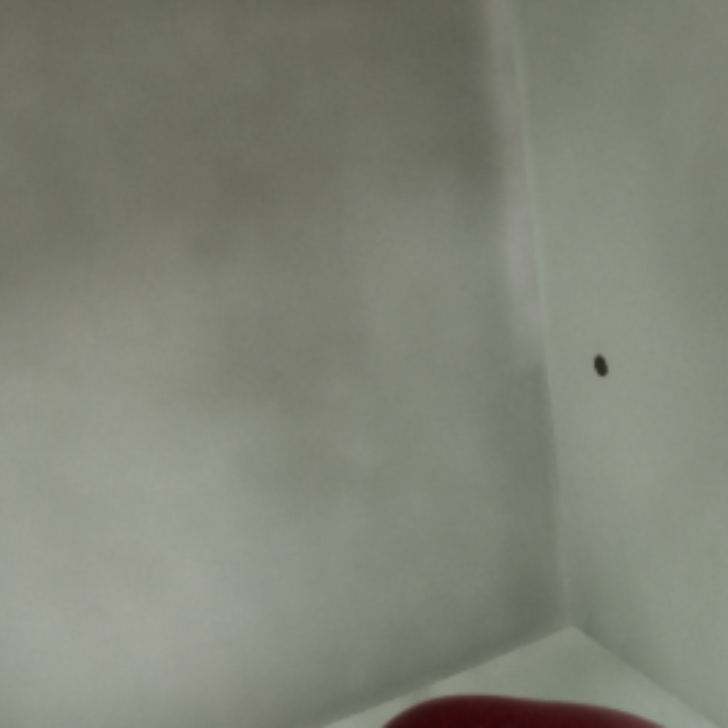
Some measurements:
(1) Under 70 centimetres from the camera, the point at 374,252? Yes or no?
Solution: yes
(2) How far does the camera sit from the point at 655,677?
Solution: 27.6 centimetres
(3) Quick check: how far is the point at 655,677 from the point at 374,252?
Solution: 17.5 centimetres
(4) Give the depth of the point at 628,563 relative to the camera.
Solution: 27.9 centimetres
(5) Range to the point at 541,252?
Solution: 29.0 centimetres
